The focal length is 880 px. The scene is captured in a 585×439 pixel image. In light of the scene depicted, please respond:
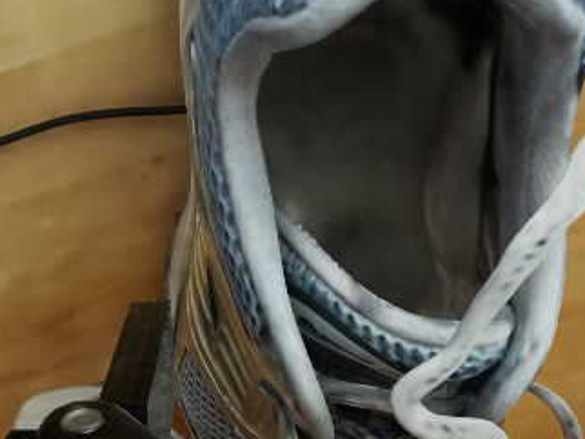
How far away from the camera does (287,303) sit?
0.576 feet

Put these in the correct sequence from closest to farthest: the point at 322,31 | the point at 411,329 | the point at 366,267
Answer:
the point at 322,31
the point at 411,329
the point at 366,267

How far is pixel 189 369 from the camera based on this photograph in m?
0.264

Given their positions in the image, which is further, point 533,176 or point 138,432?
point 533,176

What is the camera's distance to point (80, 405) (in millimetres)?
112

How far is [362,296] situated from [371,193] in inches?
3.46

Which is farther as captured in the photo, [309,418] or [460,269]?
[460,269]

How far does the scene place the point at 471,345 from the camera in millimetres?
137

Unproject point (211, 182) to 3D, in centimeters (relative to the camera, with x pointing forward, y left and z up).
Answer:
(17.9, 1.7, 0.8)

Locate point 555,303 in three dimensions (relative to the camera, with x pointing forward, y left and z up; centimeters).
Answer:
(17.4, -5.1, -1.6)

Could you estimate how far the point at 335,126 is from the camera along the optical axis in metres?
0.236

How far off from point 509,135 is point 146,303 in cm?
8.0

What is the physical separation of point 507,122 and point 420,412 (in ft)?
0.214

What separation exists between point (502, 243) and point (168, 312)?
0.249 feet

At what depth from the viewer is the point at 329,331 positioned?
17.7 cm

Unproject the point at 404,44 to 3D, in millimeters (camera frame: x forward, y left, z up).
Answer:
(220, -27, 43)

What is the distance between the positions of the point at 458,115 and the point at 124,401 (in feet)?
0.459

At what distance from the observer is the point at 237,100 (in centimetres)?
16.5

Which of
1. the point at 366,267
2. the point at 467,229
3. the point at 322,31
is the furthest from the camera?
the point at 366,267

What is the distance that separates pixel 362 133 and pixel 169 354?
0.108 m

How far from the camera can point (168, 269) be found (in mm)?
291

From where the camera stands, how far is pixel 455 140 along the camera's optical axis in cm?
23.0

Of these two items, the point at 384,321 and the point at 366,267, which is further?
the point at 366,267
